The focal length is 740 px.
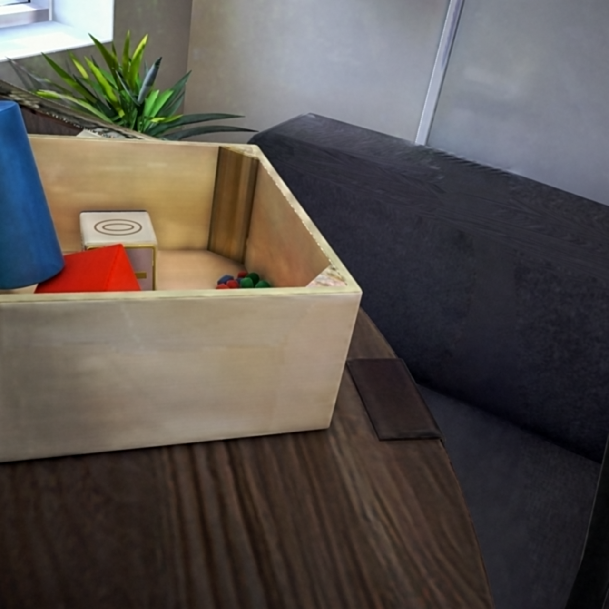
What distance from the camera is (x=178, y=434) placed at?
25.5 centimetres

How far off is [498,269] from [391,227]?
203 mm

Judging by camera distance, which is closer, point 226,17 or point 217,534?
point 217,534

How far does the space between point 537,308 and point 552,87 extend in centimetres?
41.5

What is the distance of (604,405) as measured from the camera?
1.270 meters

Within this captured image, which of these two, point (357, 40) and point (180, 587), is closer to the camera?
point (180, 587)

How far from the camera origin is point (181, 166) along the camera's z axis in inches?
13.34

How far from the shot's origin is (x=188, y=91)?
5.624 feet

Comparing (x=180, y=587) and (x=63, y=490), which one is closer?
(x=180, y=587)

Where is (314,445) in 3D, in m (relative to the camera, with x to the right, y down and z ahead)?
(0.004, 0.051, 0.271)

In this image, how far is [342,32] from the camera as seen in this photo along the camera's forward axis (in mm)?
1492

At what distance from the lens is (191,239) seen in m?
0.361

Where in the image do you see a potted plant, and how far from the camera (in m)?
(144,118), 1.274 m

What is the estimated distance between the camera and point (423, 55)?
1439 millimetres

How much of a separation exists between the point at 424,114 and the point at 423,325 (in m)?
0.434

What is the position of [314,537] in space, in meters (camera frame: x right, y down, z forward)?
(0.003, 0.074, 0.234)

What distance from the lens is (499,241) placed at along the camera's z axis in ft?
4.191

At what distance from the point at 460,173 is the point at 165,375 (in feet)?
4.006
